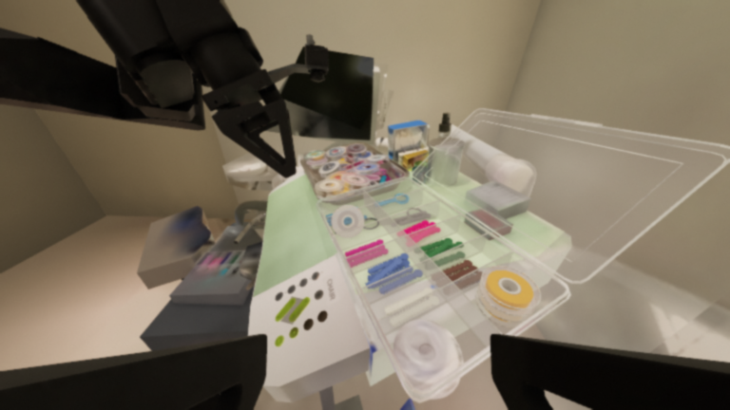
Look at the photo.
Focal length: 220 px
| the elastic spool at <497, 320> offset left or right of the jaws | Right by 124 mm |
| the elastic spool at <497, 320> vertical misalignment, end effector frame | Down by 52 mm |
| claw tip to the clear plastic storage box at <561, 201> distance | 298 mm |
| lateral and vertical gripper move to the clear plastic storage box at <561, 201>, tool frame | Right by 225 mm, up by 67 mm |
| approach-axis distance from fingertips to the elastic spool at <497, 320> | 146 mm |
